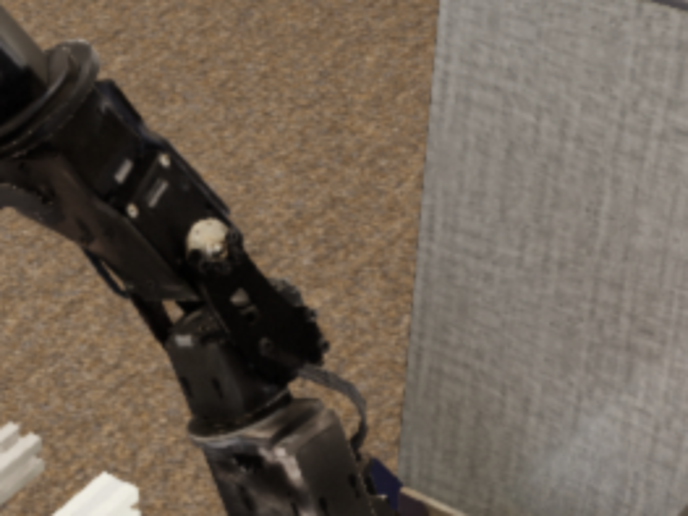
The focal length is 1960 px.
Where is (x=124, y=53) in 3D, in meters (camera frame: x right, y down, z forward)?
(-0.249, -0.232, 2.226)

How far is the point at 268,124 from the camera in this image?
6.900ft

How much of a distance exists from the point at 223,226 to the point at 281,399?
66mm

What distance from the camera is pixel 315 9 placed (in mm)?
2315

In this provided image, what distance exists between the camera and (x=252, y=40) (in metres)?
2.252

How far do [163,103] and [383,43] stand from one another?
275 mm

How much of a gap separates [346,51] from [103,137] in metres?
1.623

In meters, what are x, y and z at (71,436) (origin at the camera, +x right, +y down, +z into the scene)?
(-0.235, 0.154, 1.677)

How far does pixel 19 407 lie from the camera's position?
5.602 ft

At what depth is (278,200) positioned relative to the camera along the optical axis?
6.508ft

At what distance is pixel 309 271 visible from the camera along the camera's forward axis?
1.884 metres

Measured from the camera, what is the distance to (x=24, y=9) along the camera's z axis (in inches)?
90.98

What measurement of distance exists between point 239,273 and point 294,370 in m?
0.041

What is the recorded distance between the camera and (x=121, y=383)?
173.7 cm

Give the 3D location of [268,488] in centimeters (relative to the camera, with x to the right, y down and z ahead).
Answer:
(-2.5, 7.8, 66.1)

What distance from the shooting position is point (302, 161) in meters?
2.044

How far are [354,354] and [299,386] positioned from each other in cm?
6.7
